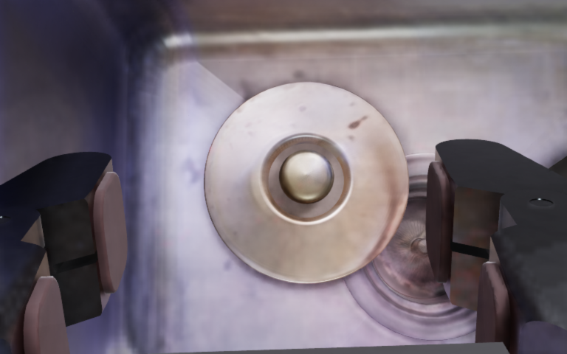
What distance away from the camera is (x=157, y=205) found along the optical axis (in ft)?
1.303

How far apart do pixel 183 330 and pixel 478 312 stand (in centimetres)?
28.0

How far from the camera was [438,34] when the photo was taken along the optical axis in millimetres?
411

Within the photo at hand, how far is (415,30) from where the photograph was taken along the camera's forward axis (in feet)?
1.347

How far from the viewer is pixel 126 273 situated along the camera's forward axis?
0.383m

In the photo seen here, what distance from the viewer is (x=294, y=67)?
0.413 meters

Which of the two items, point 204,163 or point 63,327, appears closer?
point 63,327

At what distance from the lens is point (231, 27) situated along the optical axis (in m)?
0.409

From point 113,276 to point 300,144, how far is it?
0.239 metres

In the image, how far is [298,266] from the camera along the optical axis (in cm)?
38.7

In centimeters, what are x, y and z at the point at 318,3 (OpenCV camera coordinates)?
(2.1, -10.5, 39.2)

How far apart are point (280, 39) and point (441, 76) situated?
0.342 ft

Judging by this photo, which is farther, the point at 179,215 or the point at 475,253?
the point at 179,215

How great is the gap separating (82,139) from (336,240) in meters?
0.156

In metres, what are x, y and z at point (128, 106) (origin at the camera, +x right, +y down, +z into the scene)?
(-0.095, -0.043, 0.401)

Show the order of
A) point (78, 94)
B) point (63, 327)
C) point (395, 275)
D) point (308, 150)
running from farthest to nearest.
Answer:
point (395, 275), point (308, 150), point (78, 94), point (63, 327)

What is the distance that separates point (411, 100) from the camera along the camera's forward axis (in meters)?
0.411
